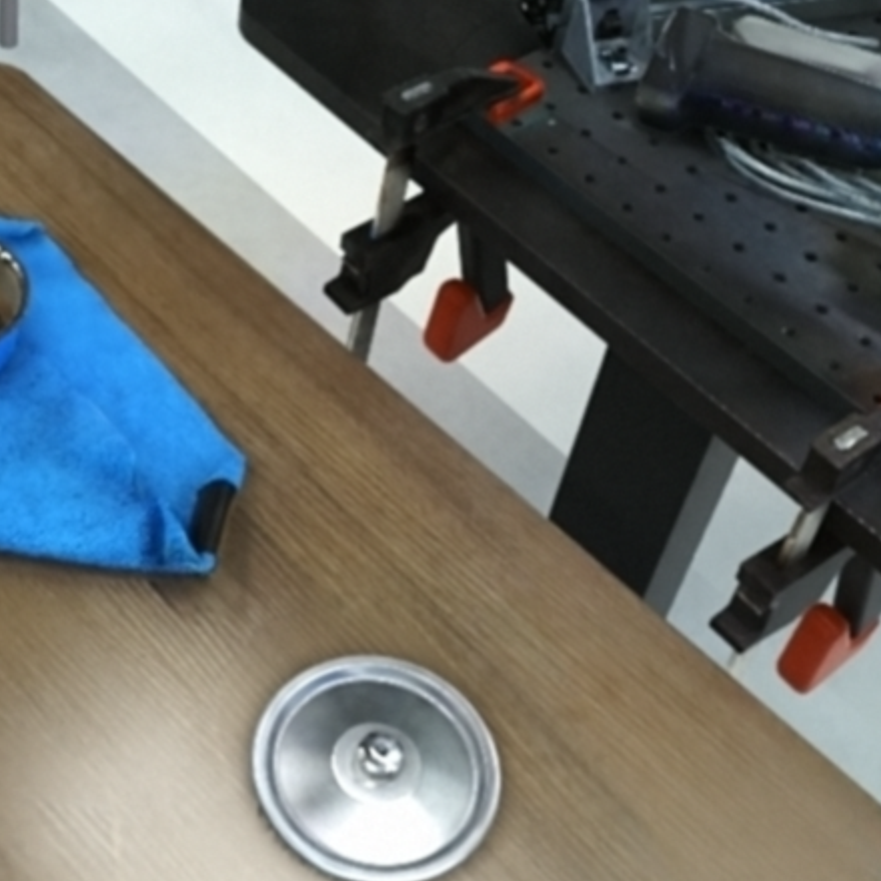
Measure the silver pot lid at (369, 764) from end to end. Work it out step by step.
Physical size ≈ 9.8 cm
Endpoints: (287, 682), (464, 859)
Size in pixels = sqrt((464 - 287)^2 + (859 - 682)^2) = 250 px
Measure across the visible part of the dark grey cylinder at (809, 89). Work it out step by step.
Physical size ≈ 6.0 cm
Endpoints: (798, 151), (820, 36)
Size in pixels = sqrt((820 - 798)^2 + (151 - 36)^2) = 117 px
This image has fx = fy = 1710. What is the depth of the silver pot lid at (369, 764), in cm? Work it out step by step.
Distance = focal length * physical size / size in pixels = 1710 * 9.8 / 250 = 67.0 cm
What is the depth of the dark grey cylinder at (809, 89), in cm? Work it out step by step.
Distance = focal length * physical size / size in pixels = 1710 * 6.0 / 117 = 87.7 cm
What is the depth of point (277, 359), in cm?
82.9
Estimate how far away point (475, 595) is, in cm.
74.5
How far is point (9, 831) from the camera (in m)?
0.64
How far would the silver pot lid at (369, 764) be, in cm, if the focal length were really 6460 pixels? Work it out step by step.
Distance = focal length * physical size / size in pixels = 6460 * 9.8 / 250 = 253.2 cm
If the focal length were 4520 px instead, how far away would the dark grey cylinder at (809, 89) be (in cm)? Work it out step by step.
Distance = focal length * physical size / size in pixels = 4520 * 6.0 / 117 = 231.8 cm
